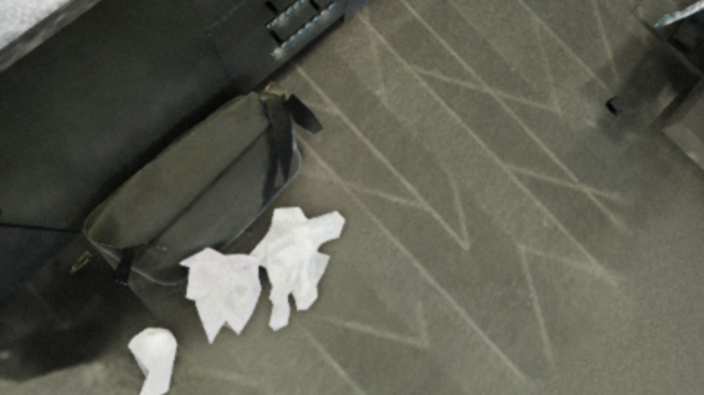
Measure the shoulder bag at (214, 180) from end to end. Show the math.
Physical size ≈ 44.5 cm
Edge pixels: (119, 261), (305, 104)
Size in the image = √((305 − 119)² + (261 − 104)²) = 243 px
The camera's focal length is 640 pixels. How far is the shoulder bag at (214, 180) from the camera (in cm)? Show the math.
Distance = focal length × physical size / size in the image = 640 × 44.5 / 243 = 117.2 cm
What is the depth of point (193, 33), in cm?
90.9
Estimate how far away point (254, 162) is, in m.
1.282
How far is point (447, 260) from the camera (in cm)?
144.7
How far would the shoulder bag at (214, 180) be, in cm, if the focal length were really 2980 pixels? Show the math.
Distance = focal length × physical size / size in the image = 2980 × 44.5 / 243 = 545.7 cm
